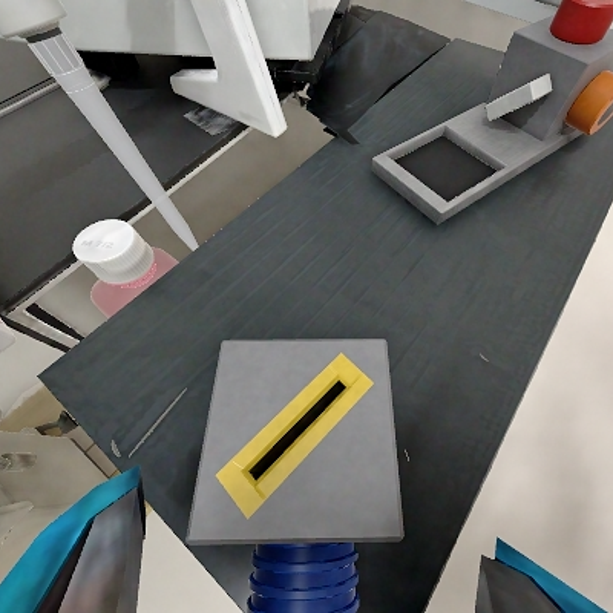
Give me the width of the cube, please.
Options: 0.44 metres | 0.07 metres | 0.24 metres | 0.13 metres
0.07 metres
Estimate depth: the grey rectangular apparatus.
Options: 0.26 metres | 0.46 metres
0.26 metres
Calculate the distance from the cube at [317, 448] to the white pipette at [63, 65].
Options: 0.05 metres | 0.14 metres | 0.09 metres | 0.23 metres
0.23 metres
